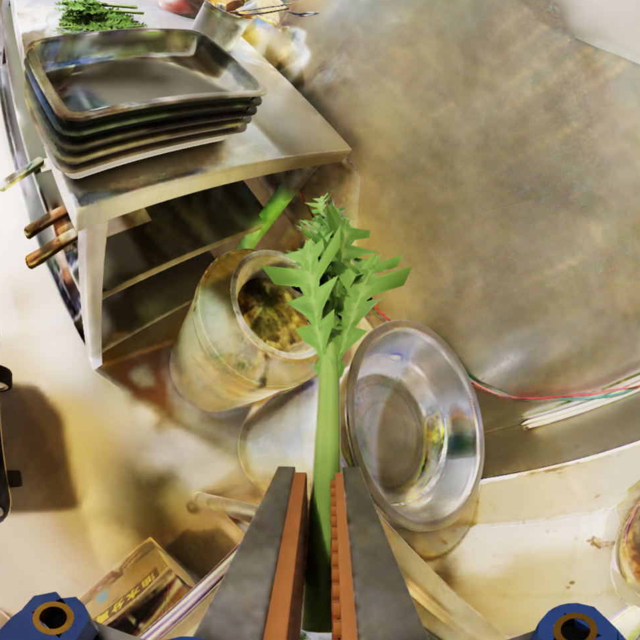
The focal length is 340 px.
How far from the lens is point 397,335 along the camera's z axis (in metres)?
0.742

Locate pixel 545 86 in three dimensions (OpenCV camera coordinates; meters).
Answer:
(0.442, -0.458, 0.442)

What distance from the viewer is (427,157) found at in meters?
0.668

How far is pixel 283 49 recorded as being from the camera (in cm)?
71.5

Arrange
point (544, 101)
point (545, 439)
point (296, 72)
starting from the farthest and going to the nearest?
point (296, 72) > point (545, 439) > point (544, 101)

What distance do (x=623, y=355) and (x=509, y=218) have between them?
43.7 centimetres

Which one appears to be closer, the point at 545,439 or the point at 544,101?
the point at 544,101

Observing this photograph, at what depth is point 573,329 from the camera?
0.626 meters

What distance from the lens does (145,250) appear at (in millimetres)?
659

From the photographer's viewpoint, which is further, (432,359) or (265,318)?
(432,359)

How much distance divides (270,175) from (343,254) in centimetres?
90.1

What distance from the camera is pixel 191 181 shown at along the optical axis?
42.6 cm

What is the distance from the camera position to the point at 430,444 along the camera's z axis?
0.809 m

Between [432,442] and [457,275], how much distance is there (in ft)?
1.426

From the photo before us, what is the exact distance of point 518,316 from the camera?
70.1cm

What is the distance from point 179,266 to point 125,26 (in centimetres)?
77.8

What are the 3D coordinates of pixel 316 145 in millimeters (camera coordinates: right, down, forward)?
(-8, -359, 629)

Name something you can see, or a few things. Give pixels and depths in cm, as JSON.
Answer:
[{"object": "steel bowl", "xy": [381, 399], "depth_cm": 78.8}, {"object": "green leafy stalk", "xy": [346, 304], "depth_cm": 13.3}]
